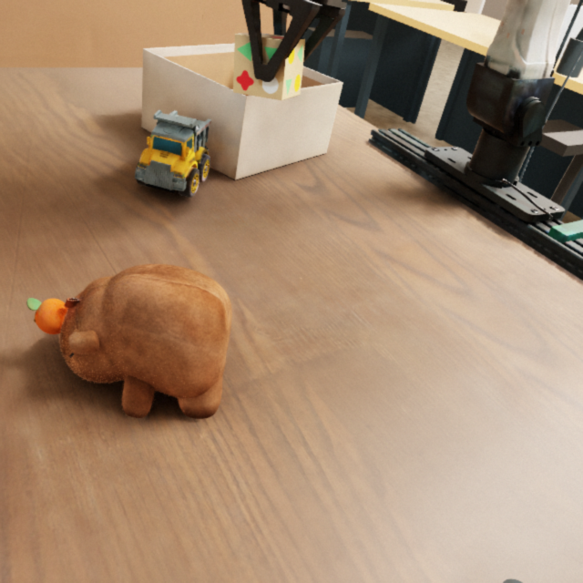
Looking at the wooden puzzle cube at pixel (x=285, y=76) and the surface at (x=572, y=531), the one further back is the wooden puzzle cube at pixel (x=285, y=76).
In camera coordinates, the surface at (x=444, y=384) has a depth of 43.0 centimetres.
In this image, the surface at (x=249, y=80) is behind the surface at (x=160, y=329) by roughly 16.4 centimetres.
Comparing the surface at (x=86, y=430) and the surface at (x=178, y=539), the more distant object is the surface at (x=86, y=430).
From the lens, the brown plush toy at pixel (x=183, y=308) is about 33.3 centimetres away.
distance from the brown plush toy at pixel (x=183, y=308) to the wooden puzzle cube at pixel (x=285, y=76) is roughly 25.8 centimetres
